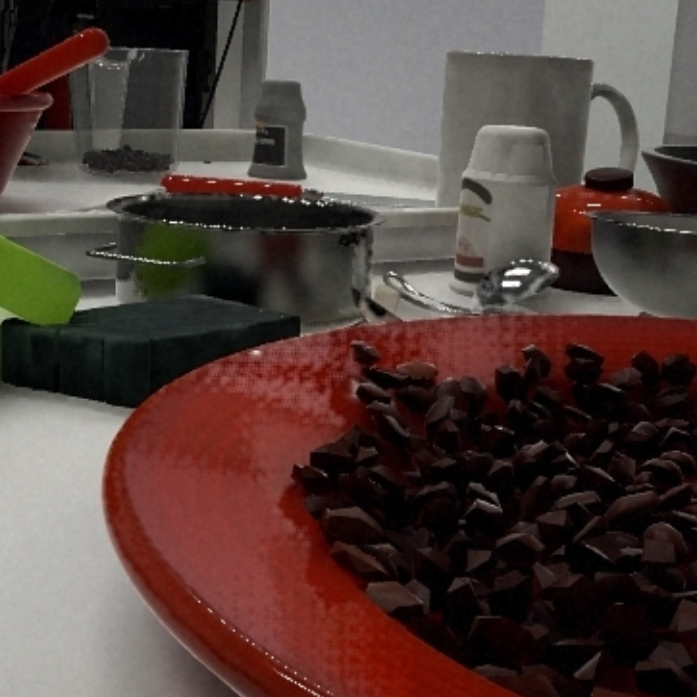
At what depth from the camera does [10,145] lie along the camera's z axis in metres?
0.544

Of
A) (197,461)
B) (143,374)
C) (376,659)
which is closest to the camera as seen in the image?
(376,659)

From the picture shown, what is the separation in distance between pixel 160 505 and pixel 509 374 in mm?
123

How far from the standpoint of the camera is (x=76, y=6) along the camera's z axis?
2.996 ft

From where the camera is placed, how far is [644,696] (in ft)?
0.591

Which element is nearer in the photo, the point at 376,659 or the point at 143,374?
the point at 376,659

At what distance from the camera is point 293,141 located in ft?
2.825

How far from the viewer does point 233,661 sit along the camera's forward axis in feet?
0.455

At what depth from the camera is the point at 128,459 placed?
20.0cm

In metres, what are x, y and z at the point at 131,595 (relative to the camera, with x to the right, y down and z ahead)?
(-0.037, 0.042, 0.207)

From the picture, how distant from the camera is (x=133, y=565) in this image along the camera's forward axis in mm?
163

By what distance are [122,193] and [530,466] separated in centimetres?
46.0

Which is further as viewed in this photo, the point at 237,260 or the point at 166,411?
the point at 237,260

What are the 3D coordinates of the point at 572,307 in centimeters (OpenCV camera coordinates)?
(9.2, -1.7, 48.7)

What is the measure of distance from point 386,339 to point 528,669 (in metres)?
0.140

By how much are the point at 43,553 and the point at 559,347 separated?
15.6cm

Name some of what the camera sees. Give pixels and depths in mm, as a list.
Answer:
- clear container (106, 97): 749 mm
- white shaker bottle (505, 185): 478 mm

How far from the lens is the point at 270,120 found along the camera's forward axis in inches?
33.61
